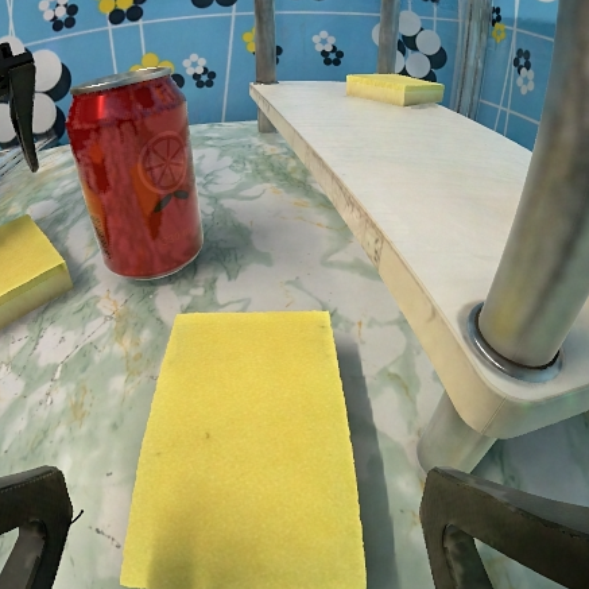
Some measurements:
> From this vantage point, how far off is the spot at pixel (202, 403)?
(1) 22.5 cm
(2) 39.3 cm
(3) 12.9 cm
(3) 12.9 cm
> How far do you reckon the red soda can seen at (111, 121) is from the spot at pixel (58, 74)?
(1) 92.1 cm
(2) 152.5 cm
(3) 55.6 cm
(3) 55.6 cm
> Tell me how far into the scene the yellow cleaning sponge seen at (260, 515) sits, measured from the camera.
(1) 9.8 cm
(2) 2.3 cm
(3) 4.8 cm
(1) 9.8 cm
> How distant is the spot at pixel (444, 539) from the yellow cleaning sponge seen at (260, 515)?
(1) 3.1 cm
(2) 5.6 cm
(2) 5.6 cm
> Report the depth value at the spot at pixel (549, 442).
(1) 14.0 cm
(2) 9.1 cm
(1) 14.0 cm
